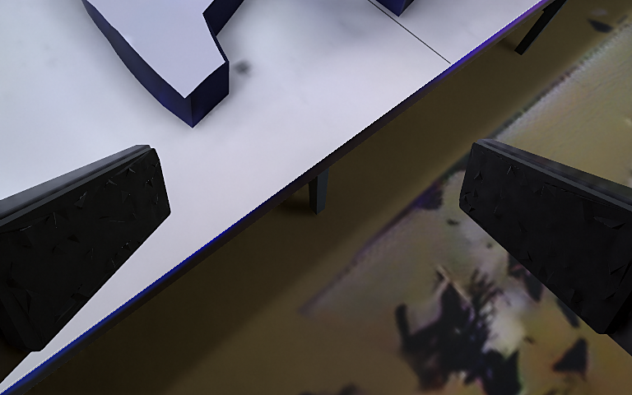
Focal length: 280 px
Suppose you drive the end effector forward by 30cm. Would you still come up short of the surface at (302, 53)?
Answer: no
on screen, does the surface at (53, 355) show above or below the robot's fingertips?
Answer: In the frame, the surface at (53, 355) is below the robot's fingertips.
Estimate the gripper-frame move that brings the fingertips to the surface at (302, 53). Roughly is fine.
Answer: Move 1cm to the left, 4cm up and 19cm forward.
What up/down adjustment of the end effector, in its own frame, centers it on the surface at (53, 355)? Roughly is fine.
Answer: Move the gripper 11cm down.
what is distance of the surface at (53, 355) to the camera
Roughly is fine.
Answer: I'd say 16cm.
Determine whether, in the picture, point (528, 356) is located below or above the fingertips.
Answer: Point (528, 356) appears below the fingertips in the picture.
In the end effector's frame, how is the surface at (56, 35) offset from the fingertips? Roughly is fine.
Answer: The TCP reaches the surface at (56, 35) after a tool-frame translation of 22cm to the left, 6cm up and 20cm forward.
